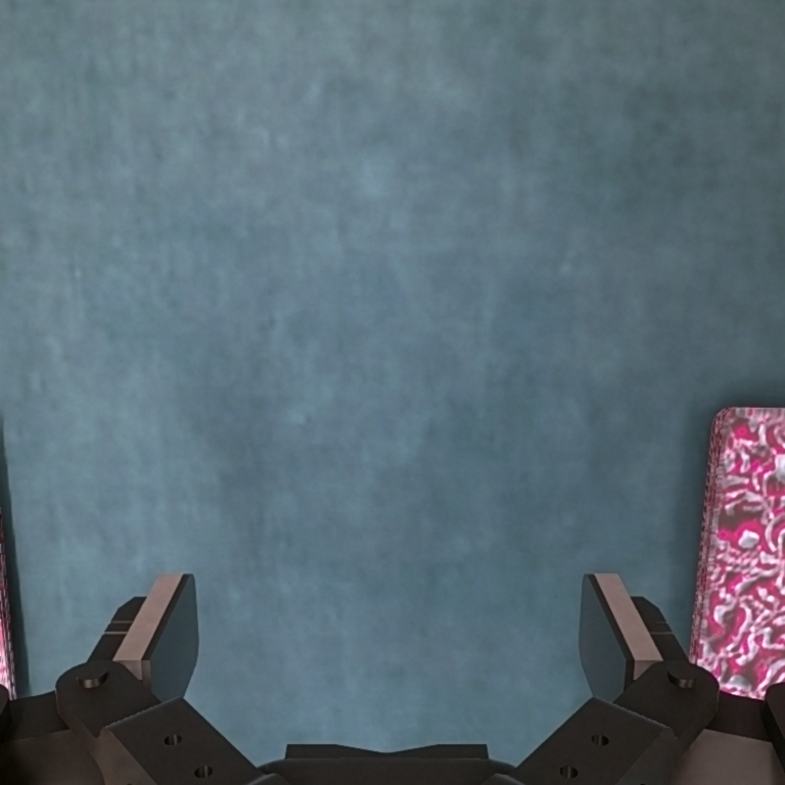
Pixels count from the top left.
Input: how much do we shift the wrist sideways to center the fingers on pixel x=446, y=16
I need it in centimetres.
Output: Around 1.3 cm right.
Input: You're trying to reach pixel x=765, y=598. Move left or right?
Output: That's right.
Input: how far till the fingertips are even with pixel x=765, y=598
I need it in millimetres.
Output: Estimated 22 mm.
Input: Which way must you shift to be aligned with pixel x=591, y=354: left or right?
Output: I'm going with right.
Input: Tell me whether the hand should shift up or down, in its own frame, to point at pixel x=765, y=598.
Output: It's down in the gripper's frame.
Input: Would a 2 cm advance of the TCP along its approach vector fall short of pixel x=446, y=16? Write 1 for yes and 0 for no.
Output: 1
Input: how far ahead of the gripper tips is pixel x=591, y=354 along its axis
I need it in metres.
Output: About 0.030 m, forward only.
